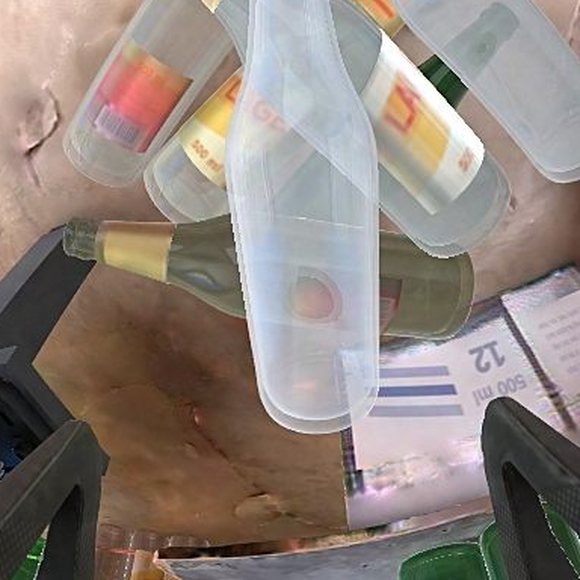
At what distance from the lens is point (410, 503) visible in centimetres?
30.9

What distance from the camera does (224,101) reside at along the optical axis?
0.280m

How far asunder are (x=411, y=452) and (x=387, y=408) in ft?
0.174

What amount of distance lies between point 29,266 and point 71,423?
0.279m

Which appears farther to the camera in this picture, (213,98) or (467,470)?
(467,470)

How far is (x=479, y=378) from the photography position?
370 mm

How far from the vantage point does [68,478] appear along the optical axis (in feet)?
0.272

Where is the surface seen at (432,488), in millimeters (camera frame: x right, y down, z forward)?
(103, 152, 311)

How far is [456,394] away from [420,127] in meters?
0.244

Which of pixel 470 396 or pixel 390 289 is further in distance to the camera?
pixel 470 396

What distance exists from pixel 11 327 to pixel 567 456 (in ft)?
1.025

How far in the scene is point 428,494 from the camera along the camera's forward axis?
0.308m

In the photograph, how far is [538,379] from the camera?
1.117ft

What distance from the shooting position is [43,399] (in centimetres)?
18.4

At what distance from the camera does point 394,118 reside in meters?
0.211

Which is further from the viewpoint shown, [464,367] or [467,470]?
[464,367]

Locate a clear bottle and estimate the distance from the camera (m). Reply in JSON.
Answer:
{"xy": [316, 249], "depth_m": 0.187}

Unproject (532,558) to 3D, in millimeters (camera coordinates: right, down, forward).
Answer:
(51, 62, 79)
